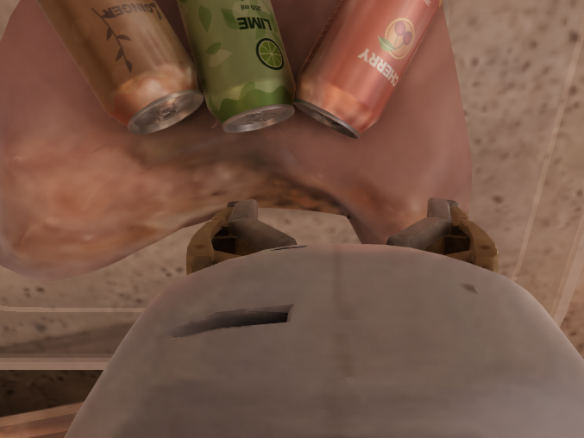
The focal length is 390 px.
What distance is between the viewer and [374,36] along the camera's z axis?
0.753ft

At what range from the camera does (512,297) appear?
64 mm

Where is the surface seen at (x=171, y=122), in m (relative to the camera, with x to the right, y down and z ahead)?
(-0.090, -0.073, 0.295)

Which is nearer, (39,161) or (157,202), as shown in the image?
(39,161)

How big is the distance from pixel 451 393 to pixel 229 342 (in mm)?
27

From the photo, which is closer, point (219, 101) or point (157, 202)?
point (219, 101)

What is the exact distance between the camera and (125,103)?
24.5 centimetres

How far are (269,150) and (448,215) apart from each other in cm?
20.7

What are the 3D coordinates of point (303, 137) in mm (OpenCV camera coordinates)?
(10, -68, 312)

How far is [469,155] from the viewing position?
0.994 feet

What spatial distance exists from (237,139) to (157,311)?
272 millimetres

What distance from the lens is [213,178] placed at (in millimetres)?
341

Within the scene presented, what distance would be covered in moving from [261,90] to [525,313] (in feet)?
0.74

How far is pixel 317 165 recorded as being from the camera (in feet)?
1.03

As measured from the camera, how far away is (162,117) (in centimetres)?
28.3

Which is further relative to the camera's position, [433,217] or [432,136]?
[432,136]

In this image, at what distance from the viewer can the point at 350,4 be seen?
23.5 centimetres

